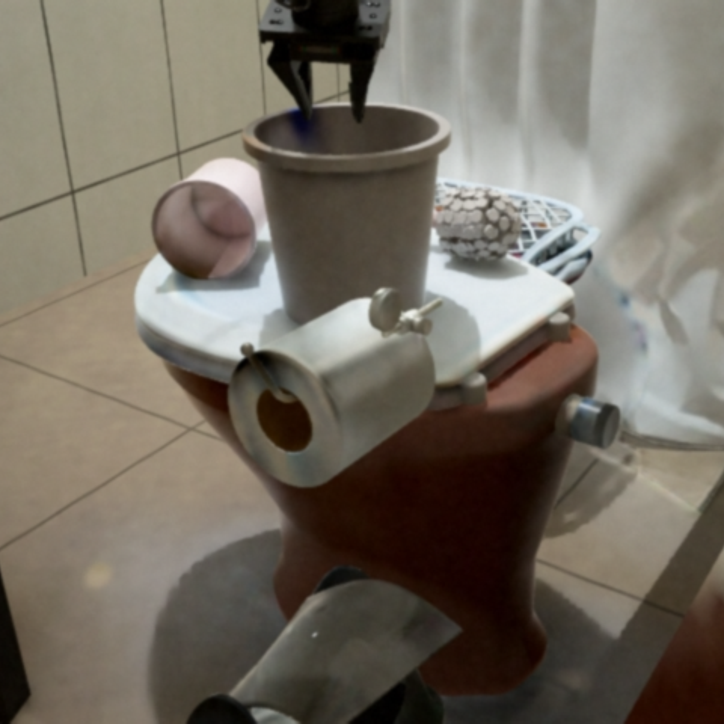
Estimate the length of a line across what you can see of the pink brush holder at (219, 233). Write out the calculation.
Real size ≈ 11.7 cm
Edges: (199, 169), (219, 280)
Size in pixels = √((219 − 199)² + (280 − 169)²) = 113 px
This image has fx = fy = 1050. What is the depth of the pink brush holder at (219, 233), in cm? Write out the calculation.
Depth = focal length × real size ÷ size in pixels = 1050 × 11.7 ÷ 113 = 108.7 cm
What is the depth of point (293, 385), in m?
0.629
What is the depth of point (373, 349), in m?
0.657
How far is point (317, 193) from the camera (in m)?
0.882
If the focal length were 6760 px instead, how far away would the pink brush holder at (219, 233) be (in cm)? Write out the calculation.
Depth = focal length × real size ÷ size in pixels = 6760 × 11.7 ÷ 113 = 699.9 cm
